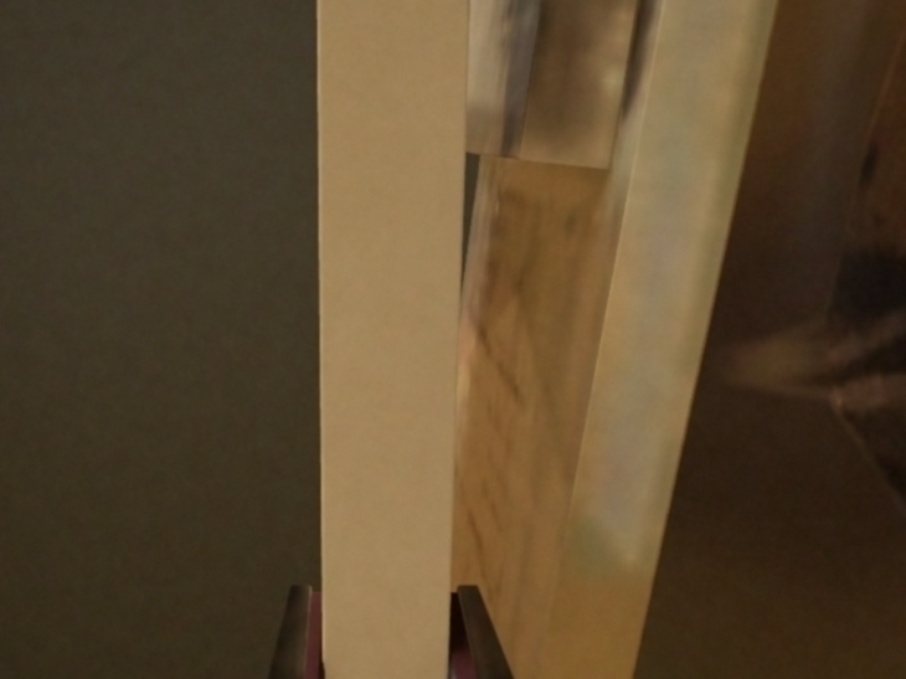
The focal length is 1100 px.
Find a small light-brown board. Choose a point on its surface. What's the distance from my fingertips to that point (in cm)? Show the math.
Where the fingertips would meet: pixel (384, 646), depth ≈ 18.8 cm
Small light-brown board: pixel (397, 428), depth ≈ 15.1 cm
Forward = object depth - fingertip depth = 15.1 - 18.8 = -3.7 cm
Right of the fingertips ≈ 0.1 cm
Down from the fingertips ≈ -3.5 cm
Distance = √(forward² + right² + down²) = √((-3.7)² + 0.1² + (-3.5)²) = 5.1 cm
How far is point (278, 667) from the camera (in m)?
0.158
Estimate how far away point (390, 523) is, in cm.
15.5
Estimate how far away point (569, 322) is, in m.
0.240
